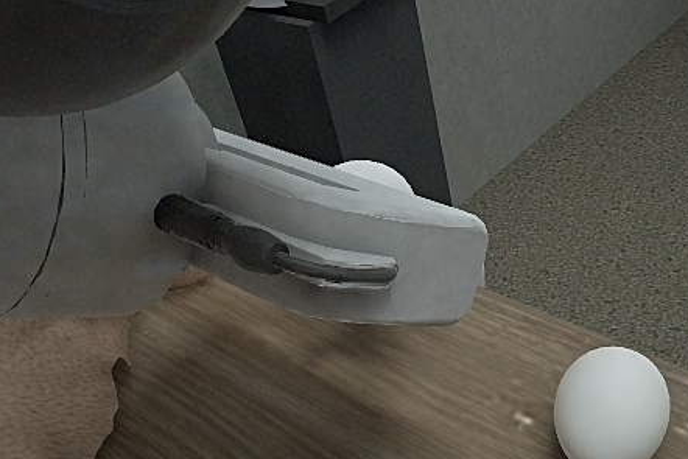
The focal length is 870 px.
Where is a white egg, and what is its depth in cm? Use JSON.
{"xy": [632, 402], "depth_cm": 32.3}
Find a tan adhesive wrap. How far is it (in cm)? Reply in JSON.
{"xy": [39, 378], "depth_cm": 41.7}
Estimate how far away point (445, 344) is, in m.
0.42
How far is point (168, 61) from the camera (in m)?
0.15
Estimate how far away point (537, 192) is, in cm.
197.9
